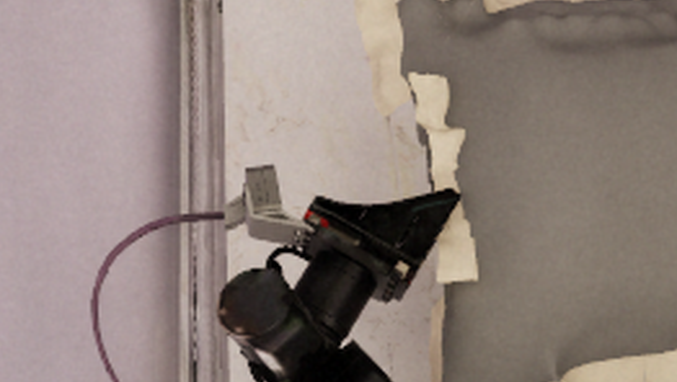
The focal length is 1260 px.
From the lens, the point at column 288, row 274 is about 5 ft away.
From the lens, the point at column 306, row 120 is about 5 ft away.
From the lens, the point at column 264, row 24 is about 5 ft away.
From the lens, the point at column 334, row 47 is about 5 ft away.
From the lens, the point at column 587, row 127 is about 3 ft away.
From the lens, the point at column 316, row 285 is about 3 ft away.
